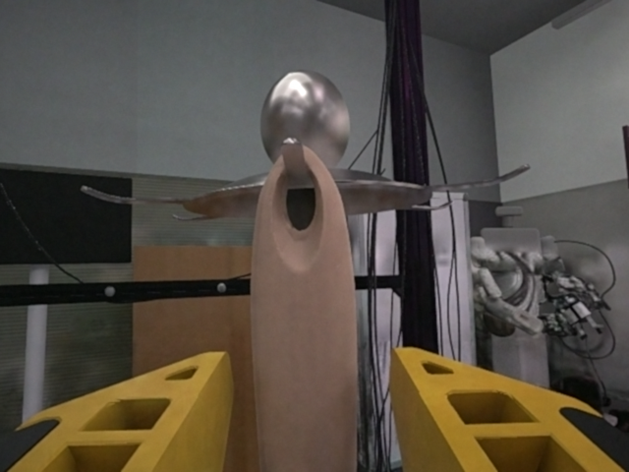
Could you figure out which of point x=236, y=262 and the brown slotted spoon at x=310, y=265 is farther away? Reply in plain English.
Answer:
point x=236, y=262
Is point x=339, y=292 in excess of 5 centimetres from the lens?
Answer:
Yes.
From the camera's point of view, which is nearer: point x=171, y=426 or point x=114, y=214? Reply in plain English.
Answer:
Point x=171, y=426, it seems.
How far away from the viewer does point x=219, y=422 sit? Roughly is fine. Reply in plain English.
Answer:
9 centimetres, roughly.
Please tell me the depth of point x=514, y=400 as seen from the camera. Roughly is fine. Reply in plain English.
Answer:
Approximately 7 centimetres.
